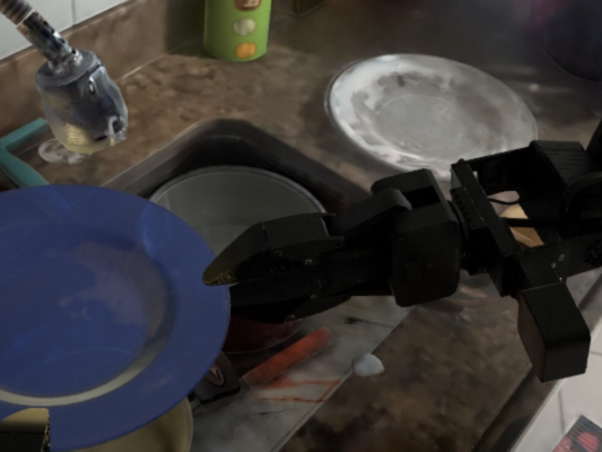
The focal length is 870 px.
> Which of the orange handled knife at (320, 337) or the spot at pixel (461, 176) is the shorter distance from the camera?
the spot at pixel (461, 176)
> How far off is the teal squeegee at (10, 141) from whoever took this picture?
about 815 millimeters
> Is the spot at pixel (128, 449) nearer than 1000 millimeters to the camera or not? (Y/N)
Y
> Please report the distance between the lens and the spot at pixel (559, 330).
about 518 millimeters
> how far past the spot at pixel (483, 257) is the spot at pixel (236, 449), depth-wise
about 189 millimeters
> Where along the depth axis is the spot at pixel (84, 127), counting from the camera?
about 550 millimeters
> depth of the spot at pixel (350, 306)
about 934 millimeters
